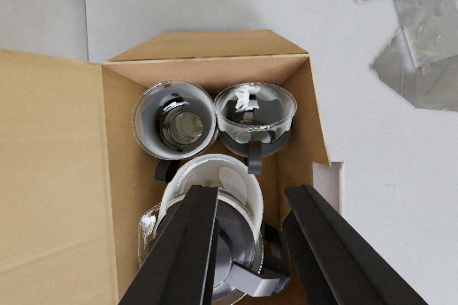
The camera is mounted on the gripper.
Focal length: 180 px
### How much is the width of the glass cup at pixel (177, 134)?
Around 3.0 inches across.

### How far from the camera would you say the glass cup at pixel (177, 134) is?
I'd estimate 8.0 inches.

